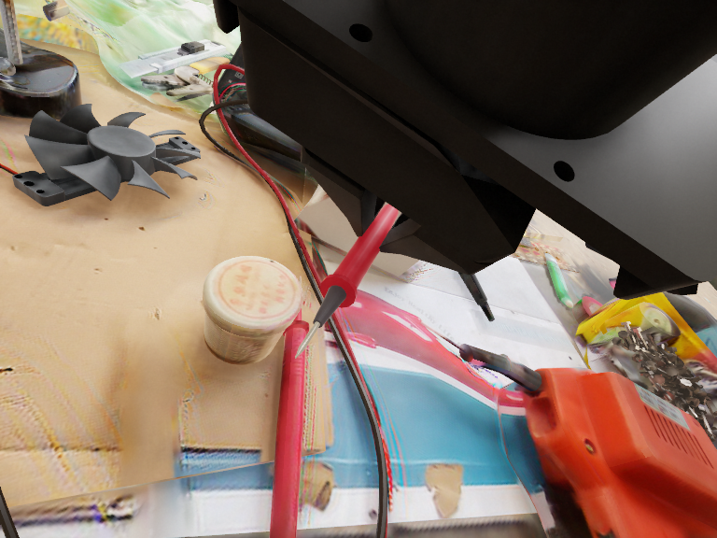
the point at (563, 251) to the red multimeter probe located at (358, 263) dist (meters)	0.539
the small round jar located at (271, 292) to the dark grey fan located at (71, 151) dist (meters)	0.149
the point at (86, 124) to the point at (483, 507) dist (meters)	0.329
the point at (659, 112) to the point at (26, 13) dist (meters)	0.400
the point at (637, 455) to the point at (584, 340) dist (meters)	0.202
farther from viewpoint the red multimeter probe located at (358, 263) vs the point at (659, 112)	red multimeter probe located at (358, 263)
